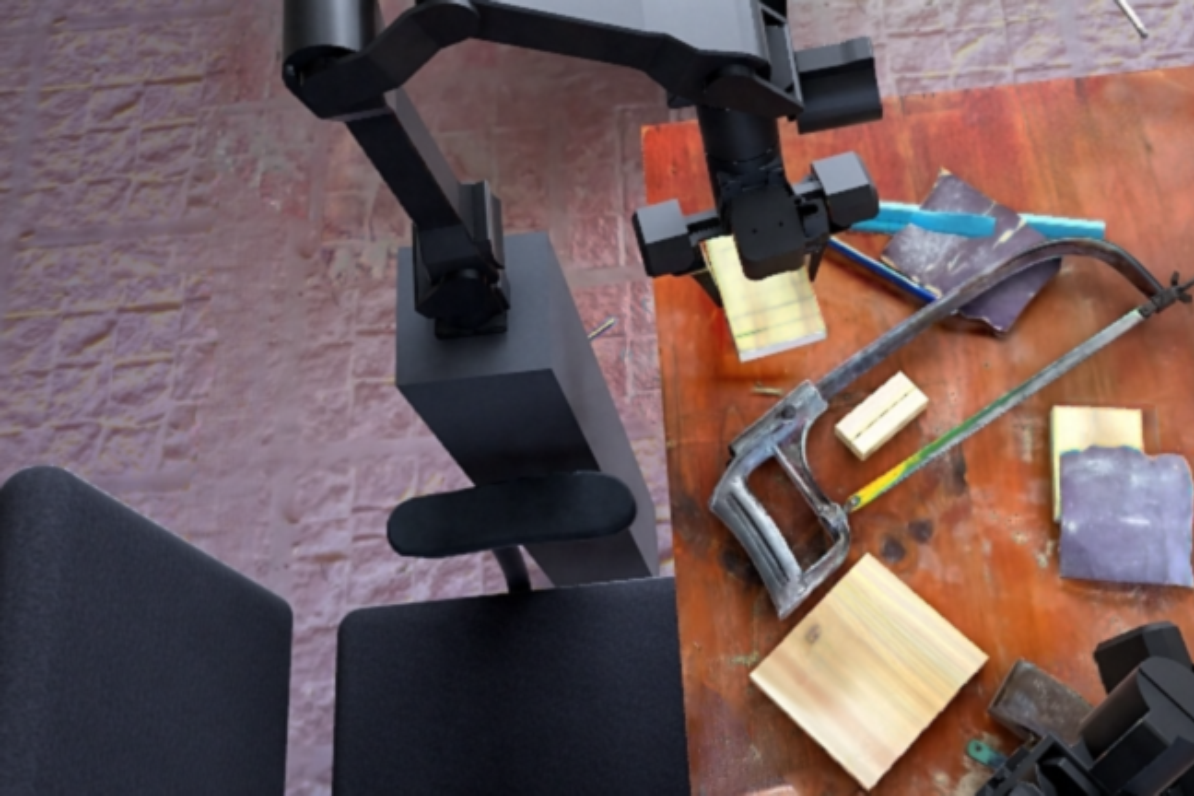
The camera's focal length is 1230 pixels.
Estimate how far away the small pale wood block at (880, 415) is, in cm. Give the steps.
Real size ≈ 7.7 cm
Edge pixels: (846, 445), (915, 387)
Apparent size = √((915 - 846)² + (445 - 387)²) = 90 px
Depth = focal length · real size / apparent size = 1230 · 7.7 / 90 = 105.2 cm
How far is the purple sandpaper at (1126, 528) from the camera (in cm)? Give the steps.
Real size ≈ 10.7 cm
Edge pixels: (1126, 448), (1126, 581)
Apparent size = 581 - 448 = 133 px
Depth = focal length · real size / apparent size = 1230 · 10.7 / 133 = 99.0 cm
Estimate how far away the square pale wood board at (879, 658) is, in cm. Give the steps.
Real size ≈ 13.6 cm
Edge pixels: (807, 734), (929, 606)
Apparent size = √((929 - 807)² + (734 - 606)²) = 177 px
Depth = focal length · real size / apparent size = 1230 · 13.6 / 177 = 94.5 cm
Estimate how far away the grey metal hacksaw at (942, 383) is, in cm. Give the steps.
Real size ≈ 41.2 cm
Edge pixels: (740, 541), (1119, 247)
Apparent size = √((1119 - 740)² + (541 - 247)²) = 480 px
Depth = focal length · real size / apparent size = 1230 · 41.2 / 480 = 105.6 cm
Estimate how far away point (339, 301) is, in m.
2.100
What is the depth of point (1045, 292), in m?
1.071
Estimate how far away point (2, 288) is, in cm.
216.5
